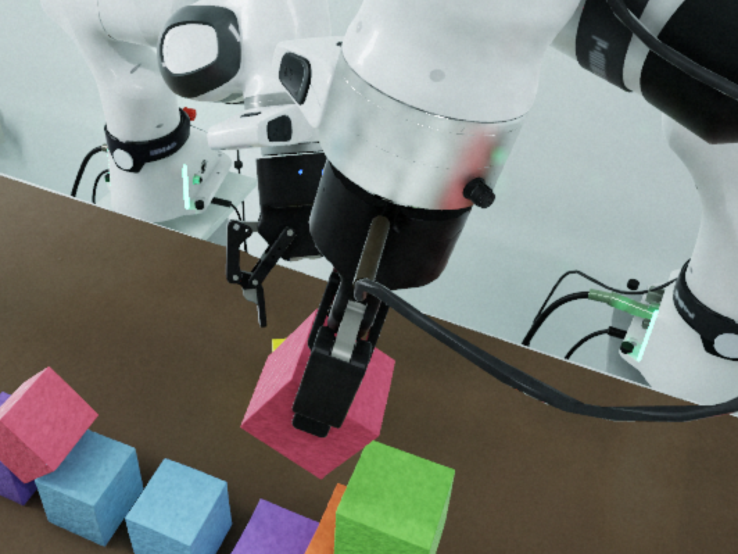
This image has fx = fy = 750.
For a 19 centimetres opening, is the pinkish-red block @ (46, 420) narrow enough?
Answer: Yes
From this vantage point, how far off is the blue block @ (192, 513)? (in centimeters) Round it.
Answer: 61 centimetres
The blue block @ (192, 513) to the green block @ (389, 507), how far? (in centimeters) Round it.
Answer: 20 centimetres
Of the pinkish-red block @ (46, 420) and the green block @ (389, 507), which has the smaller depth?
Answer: The green block
